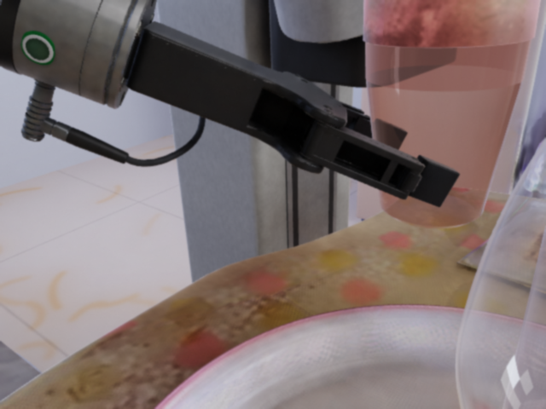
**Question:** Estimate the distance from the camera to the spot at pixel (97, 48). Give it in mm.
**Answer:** 191

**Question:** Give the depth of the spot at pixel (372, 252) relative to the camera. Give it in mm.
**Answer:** 428

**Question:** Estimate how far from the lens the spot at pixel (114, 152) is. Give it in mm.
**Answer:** 235

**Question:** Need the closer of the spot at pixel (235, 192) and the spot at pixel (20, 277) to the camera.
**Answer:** spot at pixel (235, 192)

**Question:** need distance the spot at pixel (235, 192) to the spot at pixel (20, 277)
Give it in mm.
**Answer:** 1561

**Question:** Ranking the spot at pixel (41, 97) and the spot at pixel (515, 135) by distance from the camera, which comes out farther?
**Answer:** spot at pixel (515, 135)

